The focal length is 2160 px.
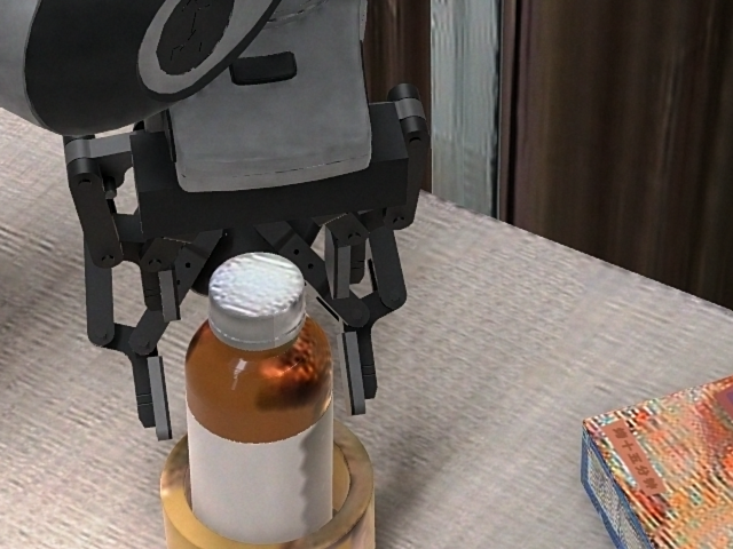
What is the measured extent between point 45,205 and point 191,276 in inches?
9.93

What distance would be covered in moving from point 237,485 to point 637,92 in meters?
0.450

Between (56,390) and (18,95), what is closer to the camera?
(18,95)

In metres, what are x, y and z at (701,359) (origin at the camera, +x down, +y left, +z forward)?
(0.043, -0.169, 1.088)

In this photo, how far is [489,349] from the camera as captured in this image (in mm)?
1099

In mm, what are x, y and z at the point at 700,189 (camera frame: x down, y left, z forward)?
(-52, -202, 1306)

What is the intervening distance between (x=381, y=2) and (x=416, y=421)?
349mm

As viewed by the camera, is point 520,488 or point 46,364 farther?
point 46,364

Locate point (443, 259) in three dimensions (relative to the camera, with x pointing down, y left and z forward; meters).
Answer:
(-0.008, -0.041, 1.149)

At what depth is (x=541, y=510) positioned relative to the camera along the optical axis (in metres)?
1.023

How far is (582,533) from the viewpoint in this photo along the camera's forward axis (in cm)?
101.2

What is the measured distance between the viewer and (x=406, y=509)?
1025mm

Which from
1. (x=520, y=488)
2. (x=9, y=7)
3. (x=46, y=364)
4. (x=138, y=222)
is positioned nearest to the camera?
(x=9, y=7)

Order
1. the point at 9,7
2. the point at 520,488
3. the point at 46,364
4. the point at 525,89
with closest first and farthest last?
the point at 9,7 → the point at 520,488 → the point at 46,364 → the point at 525,89

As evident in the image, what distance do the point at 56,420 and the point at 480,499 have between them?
0.215 metres

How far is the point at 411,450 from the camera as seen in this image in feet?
3.452

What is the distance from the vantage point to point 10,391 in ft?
3.561

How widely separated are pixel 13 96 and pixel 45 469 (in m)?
0.465

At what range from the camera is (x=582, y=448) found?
1.017 metres

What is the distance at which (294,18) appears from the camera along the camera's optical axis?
0.704m

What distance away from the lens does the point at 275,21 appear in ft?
2.301

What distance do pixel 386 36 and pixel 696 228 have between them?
225 millimetres

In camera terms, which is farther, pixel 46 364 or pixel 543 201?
pixel 543 201
